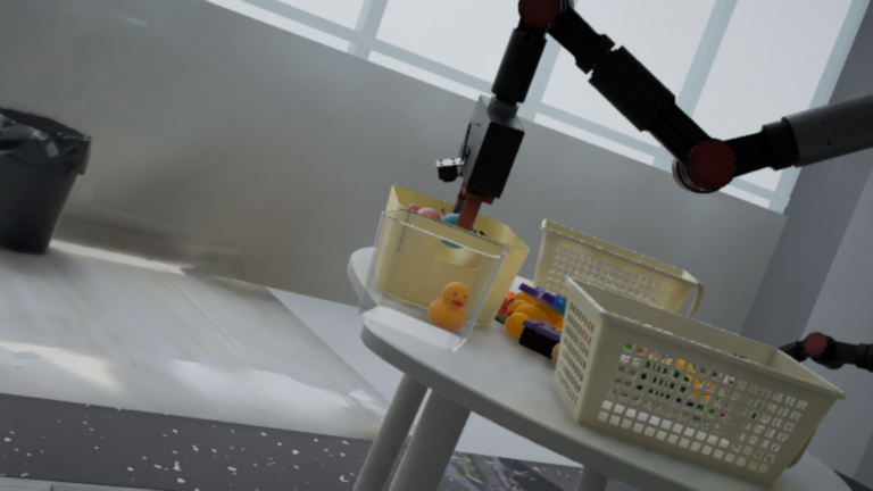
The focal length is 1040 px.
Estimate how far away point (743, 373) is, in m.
0.912
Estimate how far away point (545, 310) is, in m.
1.253
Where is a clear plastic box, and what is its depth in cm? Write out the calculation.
Location: (434, 265)
Endpoints: (370, 258), (484, 303)
Span in pixels = √((484 - 370)² + (303 - 258)²) = 123 px
True span ≈ 12.1 cm
Distance from the camera = focal length × true span / span in pixels = 1040 × 12.1 / 123 = 102.3 cm
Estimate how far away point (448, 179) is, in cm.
129.9
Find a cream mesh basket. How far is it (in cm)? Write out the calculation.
Location: (767, 467)
Endpoints: (559, 345), (813, 433)
Span in pixels = √((813 - 559)² + (433 - 345)²) = 269 px
True span ≈ 24.2 cm
Distance from the camera = focal length × true span / span in pixels = 1040 × 24.2 / 269 = 93.6 cm
